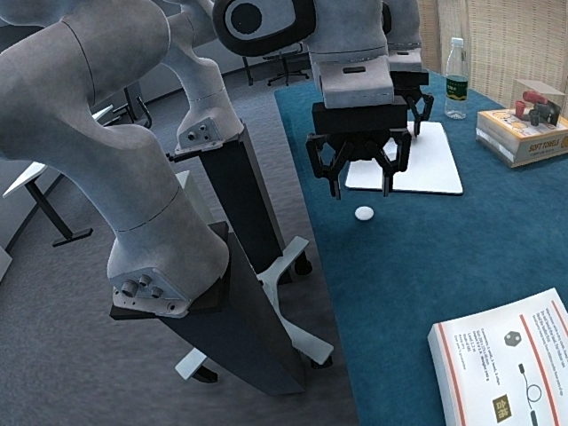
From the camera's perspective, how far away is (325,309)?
3.499 feet

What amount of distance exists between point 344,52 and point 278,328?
2.025ft

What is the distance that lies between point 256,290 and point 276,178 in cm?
138.6

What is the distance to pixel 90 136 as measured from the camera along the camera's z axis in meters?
0.197

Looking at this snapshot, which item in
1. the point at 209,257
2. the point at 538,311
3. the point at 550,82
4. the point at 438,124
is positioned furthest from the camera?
the point at 550,82

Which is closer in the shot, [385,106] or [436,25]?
[385,106]

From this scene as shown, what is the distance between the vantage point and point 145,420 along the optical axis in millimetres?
792

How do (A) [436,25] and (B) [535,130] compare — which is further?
(A) [436,25]

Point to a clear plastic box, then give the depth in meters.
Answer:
(531,106), 0.360 meters

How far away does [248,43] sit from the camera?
0.730 ft

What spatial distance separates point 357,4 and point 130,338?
4.948 ft

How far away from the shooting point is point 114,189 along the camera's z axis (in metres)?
0.241

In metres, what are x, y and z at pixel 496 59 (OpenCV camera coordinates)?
(0.905, -0.656, 0.759)

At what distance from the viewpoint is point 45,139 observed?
0.549 ft

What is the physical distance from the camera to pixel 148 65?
0.245 meters

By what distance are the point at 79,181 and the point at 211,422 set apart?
0.997 meters

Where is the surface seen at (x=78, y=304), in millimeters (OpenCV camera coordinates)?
(-1360, 608, 1348)

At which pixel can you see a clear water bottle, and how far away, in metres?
(453, 63), 0.503 metres

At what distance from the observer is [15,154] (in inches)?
6.09
